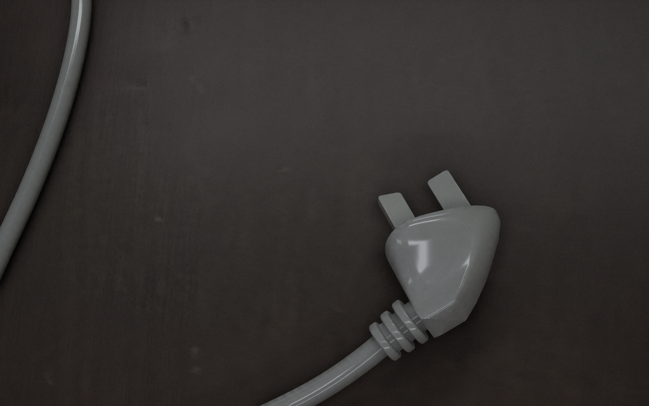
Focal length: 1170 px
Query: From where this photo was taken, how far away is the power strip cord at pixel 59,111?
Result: 36.6 cm
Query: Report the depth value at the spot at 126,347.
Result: 34.1 cm
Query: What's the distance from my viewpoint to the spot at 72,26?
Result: 37.8 cm
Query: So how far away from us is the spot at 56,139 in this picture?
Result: 36.4 cm
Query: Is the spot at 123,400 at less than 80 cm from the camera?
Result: yes
